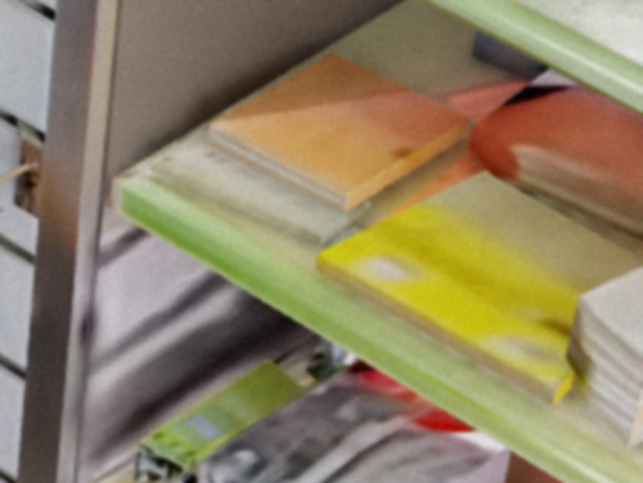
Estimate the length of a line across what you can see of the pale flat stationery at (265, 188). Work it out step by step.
Actual span ~ 13.6 cm
Edges: (170, 148), (347, 224)
Span in the image = sqrt((347 - 170)**2 + (224 - 148)**2) = 193 px
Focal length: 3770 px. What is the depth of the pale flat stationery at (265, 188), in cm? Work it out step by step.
Distance = focal length * actual span / span in the image = 3770 * 13.6 / 193 = 265.7 cm
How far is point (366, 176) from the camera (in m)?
2.518
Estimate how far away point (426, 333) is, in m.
2.417
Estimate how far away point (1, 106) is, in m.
2.582
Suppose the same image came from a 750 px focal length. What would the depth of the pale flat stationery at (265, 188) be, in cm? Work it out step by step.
Distance = focal length * actual span / span in the image = 750 * 13.6 / 193 = 52.8 cm
